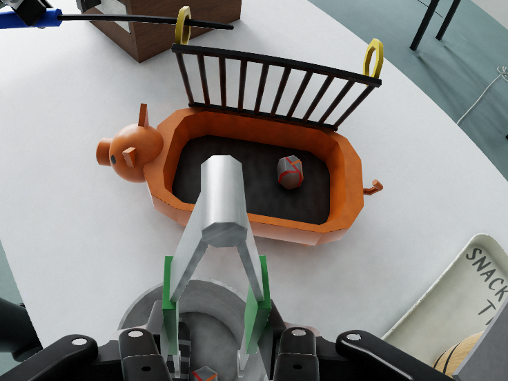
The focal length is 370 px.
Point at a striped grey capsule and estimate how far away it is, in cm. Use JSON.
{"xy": [291, 174], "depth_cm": 32.9}
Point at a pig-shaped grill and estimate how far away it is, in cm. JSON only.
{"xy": [177, 186], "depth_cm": 34.8}
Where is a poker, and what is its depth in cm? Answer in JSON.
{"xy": [45, 21], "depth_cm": 25.4}
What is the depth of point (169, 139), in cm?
33.6
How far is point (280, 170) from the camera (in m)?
0.338
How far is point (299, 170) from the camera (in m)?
0.331
